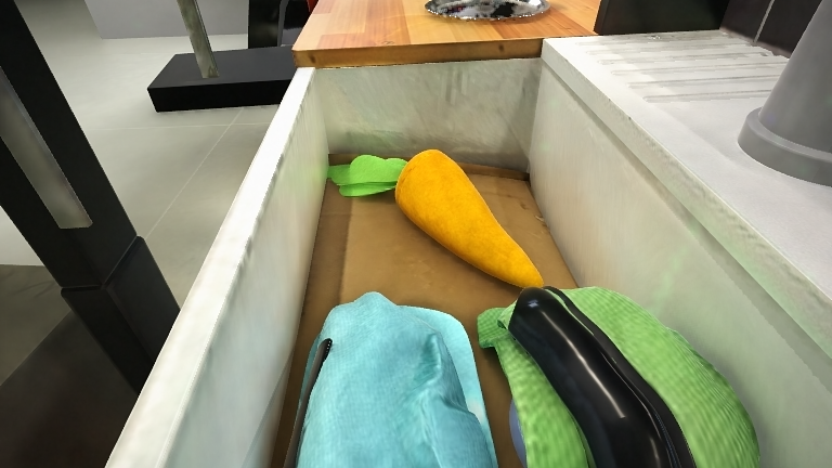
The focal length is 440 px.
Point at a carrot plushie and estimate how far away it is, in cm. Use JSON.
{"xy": [462, 221], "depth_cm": 23.2}
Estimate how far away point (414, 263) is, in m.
0.24
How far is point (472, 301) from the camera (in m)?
0.22
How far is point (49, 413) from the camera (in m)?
0.49
